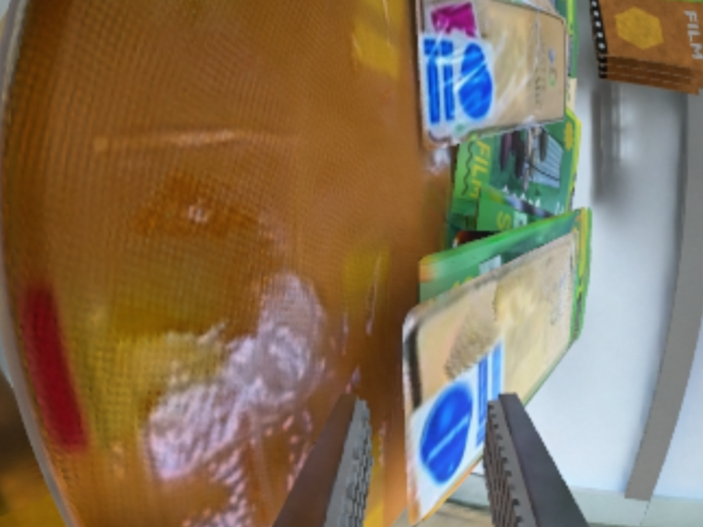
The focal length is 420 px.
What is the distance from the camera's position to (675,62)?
41.9 centimetres

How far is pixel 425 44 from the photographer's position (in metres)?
0.142

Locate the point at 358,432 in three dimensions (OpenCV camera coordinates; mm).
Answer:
(1, 38, 89)

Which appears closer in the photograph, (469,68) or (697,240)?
(469,68)

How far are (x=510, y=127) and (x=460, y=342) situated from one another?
0.446 feet

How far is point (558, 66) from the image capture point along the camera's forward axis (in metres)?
0.230

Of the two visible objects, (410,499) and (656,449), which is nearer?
(410,499)

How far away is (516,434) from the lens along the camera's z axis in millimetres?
80

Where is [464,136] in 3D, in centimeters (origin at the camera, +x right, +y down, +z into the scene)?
(4.8, -5.6, 17.3)

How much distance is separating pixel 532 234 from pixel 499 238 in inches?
1.27

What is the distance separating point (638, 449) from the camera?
682mm

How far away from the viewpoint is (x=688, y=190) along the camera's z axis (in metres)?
0.565

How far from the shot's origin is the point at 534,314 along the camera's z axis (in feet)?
0.543

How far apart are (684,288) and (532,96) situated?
2.111ft

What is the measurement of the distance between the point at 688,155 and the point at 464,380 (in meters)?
0.738

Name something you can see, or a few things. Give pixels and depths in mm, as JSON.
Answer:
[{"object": "beige rectangular package", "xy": [525, 297], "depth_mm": 154}, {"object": "orange hanging pack", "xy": [643, 22], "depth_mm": 433}]

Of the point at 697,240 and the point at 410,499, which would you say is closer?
the point at 410,499

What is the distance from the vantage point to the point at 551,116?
0.237 meters
